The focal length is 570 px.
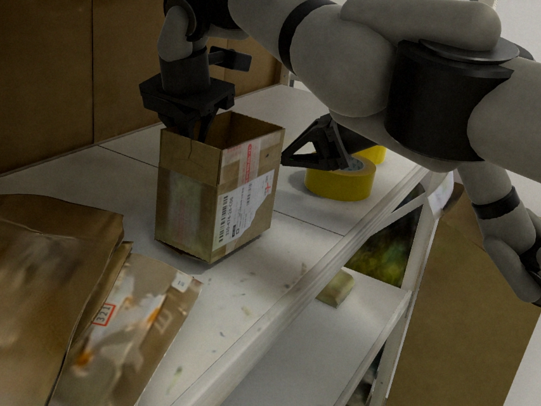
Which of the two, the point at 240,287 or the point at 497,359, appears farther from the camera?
the point at 497,359

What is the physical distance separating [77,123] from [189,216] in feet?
1.365

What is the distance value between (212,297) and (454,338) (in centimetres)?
105.8

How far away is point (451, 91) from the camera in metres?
0.343

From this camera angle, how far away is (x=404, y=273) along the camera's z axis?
1.659 metres

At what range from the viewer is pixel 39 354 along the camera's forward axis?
17.20 inches

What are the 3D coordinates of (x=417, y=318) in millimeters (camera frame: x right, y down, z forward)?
(402, 315, 1566)

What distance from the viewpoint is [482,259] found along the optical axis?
55.92 inches

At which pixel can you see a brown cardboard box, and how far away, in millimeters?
(218, 208), 675 millimeters

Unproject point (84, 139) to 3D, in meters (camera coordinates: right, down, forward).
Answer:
(-0.331, -0.113, 1.029)

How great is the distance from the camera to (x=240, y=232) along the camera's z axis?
74.2 cm

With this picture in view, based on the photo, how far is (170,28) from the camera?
59.7 centimetres

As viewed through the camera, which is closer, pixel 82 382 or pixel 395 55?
pixel 395 55

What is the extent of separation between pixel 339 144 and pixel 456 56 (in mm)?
460

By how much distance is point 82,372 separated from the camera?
19.08 inches

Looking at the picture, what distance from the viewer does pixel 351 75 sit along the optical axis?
384 millimetres

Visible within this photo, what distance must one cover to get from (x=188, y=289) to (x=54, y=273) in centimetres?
15.9

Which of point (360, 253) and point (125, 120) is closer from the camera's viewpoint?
point (125, 120)
